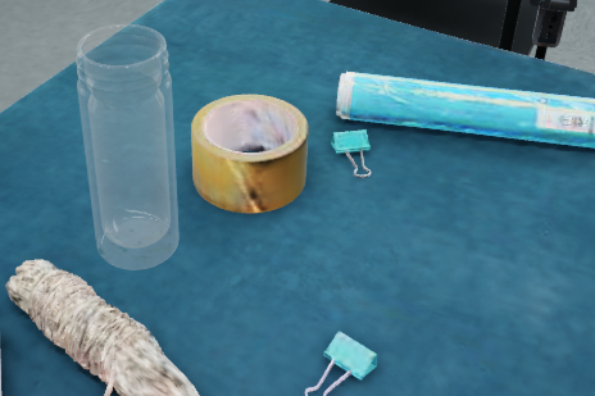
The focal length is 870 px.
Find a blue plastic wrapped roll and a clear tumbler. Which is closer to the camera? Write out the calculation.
Blue plastic wrapped roll: at (571, 122), depth ~ 79.4 cm
Clear tumbler: at (140, 153), depth ~ 61.1 cm
Compare the depths: 61.1 < 79.4
Closer to the camera: clear tumbler
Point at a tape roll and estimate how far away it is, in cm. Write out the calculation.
Location: (289, 128)
Endpoints: (192, 153), (307, 153)
Size in the image = 307 - 192 = 115 px
Physical size ~ 9.8 cm
Distance from the camera = focal length * physical size / size in the image = 870 * 9.8 / 115 = 74.1 cm
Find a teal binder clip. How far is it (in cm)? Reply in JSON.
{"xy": [345, 347], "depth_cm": 60.2}
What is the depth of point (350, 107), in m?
0.825
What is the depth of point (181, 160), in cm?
79.3
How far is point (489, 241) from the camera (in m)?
0.711
